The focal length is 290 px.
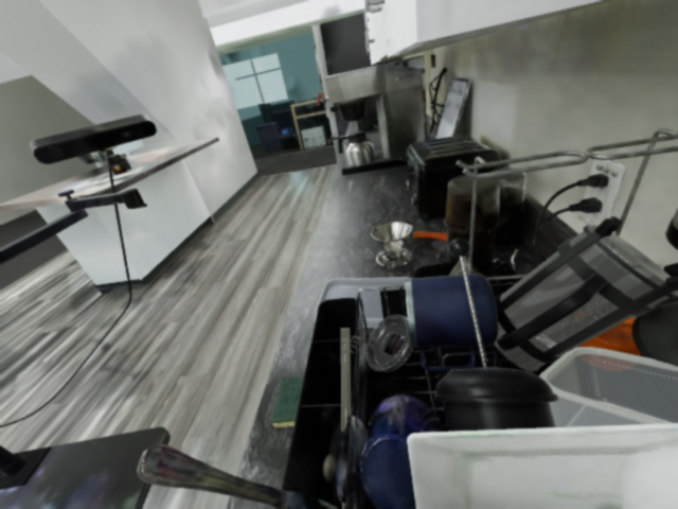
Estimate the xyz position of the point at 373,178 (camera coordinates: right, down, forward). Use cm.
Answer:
(16.3, -35.9, 139.3)

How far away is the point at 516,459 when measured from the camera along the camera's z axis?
207 mm

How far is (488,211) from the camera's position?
1.962ft

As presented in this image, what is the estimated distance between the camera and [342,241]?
0.93m

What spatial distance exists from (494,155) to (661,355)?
0.66 meters

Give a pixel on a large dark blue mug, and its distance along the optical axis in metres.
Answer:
(430, 296), 0.348 metres

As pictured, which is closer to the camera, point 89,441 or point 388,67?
point 89,441

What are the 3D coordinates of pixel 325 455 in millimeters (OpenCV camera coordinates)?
(-16, 247, 362)

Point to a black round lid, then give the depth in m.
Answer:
[470,396], 0.245 m

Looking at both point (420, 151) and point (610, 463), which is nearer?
point (610, 463)

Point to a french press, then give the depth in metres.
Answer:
[620,277], 0.285 metres

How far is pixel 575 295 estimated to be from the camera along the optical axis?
0.27 metres

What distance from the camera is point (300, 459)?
296 mm

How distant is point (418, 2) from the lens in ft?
0.70

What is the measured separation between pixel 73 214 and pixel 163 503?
1.25 m

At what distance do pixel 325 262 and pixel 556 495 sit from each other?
67.8 cm

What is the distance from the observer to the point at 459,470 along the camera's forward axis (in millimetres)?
215

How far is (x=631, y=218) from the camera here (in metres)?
0.44

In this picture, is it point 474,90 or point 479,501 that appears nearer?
point 479,501

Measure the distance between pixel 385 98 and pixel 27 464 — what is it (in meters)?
1.57
